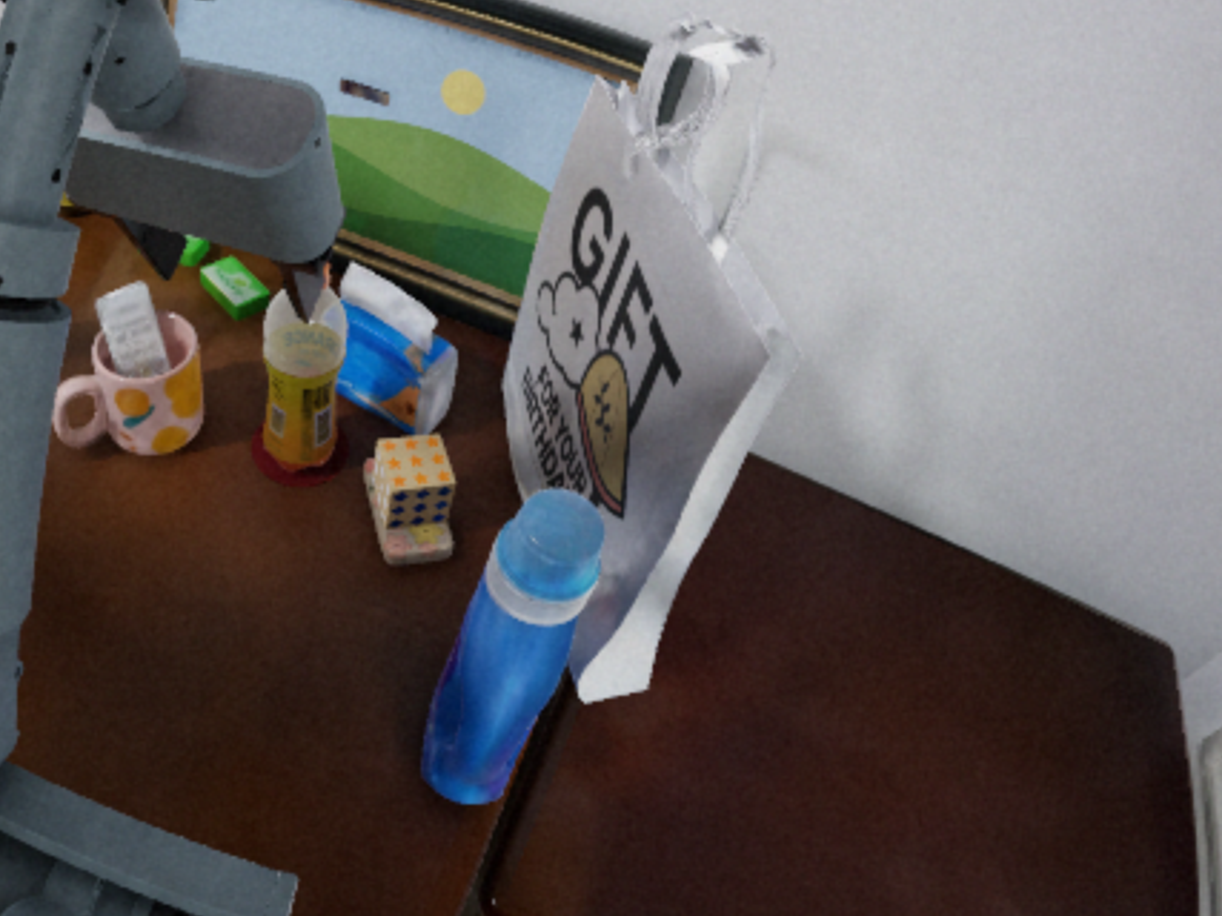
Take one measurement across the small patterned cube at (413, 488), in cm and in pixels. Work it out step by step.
Actual span ≈ 7.5 cm
Edge pixels: (409, 438), (417, 526)
Span in the image = sqrt((417 - 409)^2 + (526 - 438)^2) = 88 px
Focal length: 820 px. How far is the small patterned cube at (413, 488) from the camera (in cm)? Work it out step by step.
Distance = focal length * actual span / span in the image = 820 * 7.5 / 88 = 69.9 cm
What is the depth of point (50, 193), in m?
0.183
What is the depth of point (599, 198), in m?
0.602
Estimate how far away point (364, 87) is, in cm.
78.9
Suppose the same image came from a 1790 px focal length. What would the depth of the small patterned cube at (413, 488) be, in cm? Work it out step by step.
Distance = focal length * actual span / span in the image = 1790 * 7.5 / 88 = 152.6 cm
